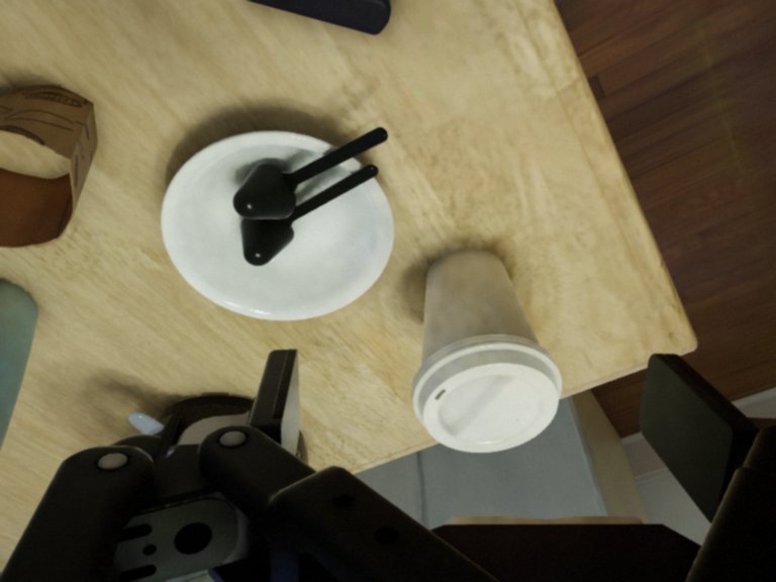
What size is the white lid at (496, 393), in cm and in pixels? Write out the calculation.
Real size ≈ 8.6 cm
Edges: (411, 393), (560, 393)
Size in the image = 560 - 411 = 149 px
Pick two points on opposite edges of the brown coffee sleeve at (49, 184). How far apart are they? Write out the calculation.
Real size ≈ 8.8 cm
Edges: (49, 84), (49, 245)
Size in the image = 245 - 84 = 161 px
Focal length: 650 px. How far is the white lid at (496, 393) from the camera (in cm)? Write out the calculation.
Depth = focal length * real size / size in the image = 650 * 8.6 / 149 = 37.5 cm
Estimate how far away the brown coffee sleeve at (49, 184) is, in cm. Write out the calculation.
Depth = focal length * real size / size in the image = 650 * 8.8 / 161 = 35.5 cm
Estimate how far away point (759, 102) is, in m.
1.37
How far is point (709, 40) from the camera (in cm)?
127.7
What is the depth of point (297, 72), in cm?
36.5
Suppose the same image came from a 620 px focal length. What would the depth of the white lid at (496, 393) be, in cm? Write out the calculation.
Depth = focal length * real size / size in the image = 620 * 8.6 / 149 = 35.8 cm
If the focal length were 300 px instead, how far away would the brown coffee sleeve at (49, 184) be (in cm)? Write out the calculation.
Depth = focal length * real size / size in the image = 300 * 8.8 / 161 = 16.4 cm
